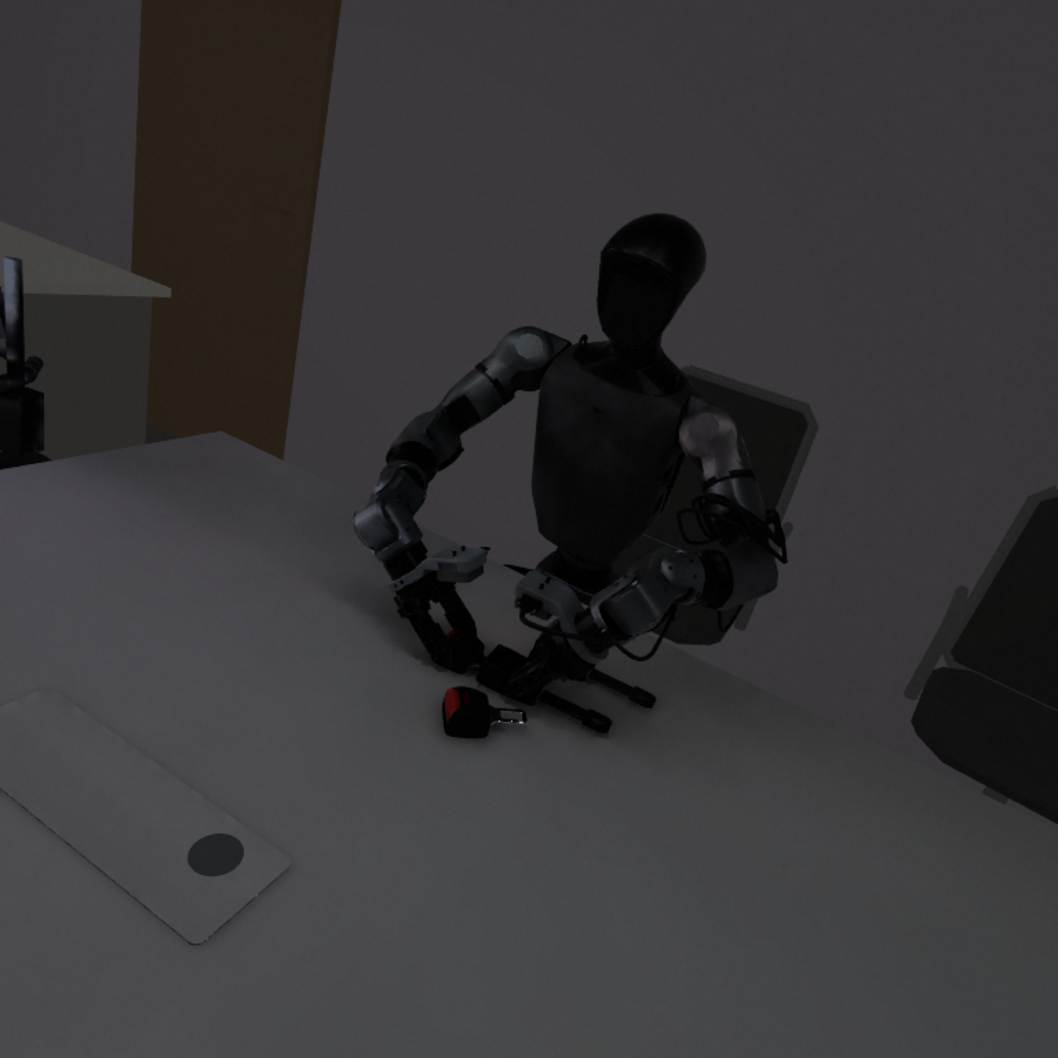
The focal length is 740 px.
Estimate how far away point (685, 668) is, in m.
0.986
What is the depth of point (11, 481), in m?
0.991
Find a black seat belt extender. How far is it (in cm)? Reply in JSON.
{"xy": [466, 656], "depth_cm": 83.9}
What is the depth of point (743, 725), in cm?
89.8
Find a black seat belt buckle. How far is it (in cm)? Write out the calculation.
Position in the image: (506, 664)
Endpoints: (485, 687), (515, 651)
Span in the image = sqrt((515 - 485)^2 + (687 - 651)^2) = 47 px
True span ≈ 5.5 cm
Depth = focal length * true span / span in the image = 740 * 5.5 / 47 = 86.6 cm
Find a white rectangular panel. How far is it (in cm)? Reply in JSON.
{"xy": [170, 858], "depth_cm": 54.5}
